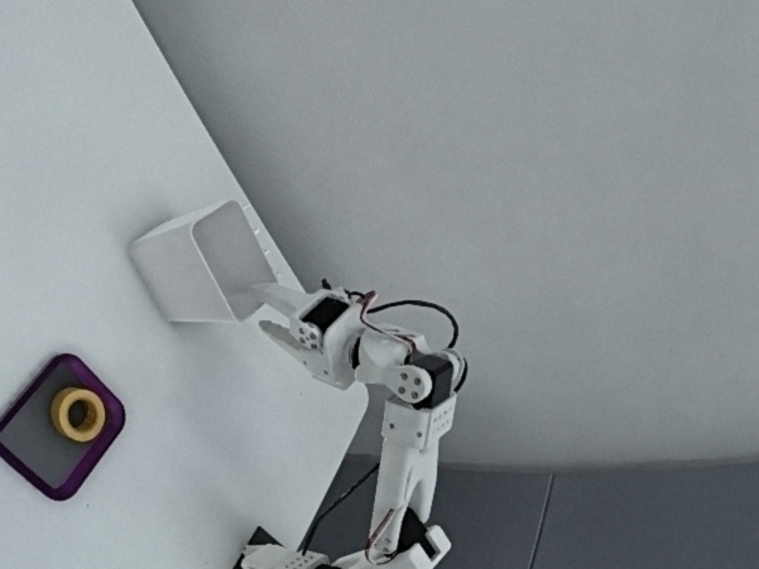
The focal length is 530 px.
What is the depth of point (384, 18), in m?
0.47
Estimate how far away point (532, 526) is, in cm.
68.5
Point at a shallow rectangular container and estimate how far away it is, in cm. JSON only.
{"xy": [20, 427], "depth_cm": 33.7}
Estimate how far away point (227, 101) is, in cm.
60.6
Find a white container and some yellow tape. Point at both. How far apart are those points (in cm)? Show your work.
White container: pixel (211, 285), depth ≈ 40.7 cm
Yellow tape: pixel (62, 403), depth ≈ 35.5 cm
Difference across the image ≈ 14.4 cm
Depth difference = 40.7 − 35.5 = 5.2 cm
Straight-line distance = √(difference across the image² + depth difference²) = √(14.4² + 5.2²) = 15.3 cm
